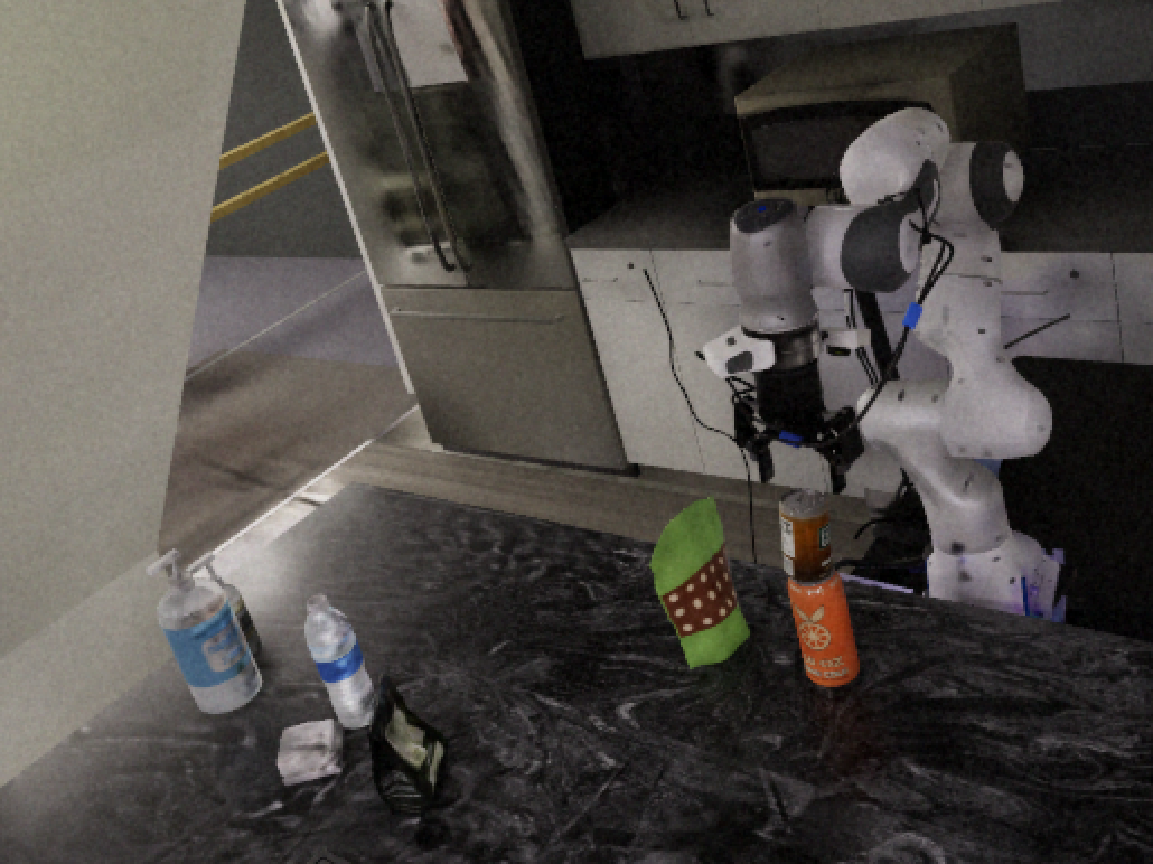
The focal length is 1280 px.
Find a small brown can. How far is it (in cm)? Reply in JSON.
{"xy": [813, 529], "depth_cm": 151.7}
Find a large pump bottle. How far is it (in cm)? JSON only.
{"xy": [225, 652], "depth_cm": 190.1}
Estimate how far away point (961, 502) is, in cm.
179.0
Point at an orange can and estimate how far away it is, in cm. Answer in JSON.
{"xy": [816, 598], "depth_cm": 154.8}
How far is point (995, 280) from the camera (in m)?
1.772
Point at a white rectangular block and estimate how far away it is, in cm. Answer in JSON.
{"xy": [314, 757], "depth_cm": 173.1}
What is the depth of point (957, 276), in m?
1.767
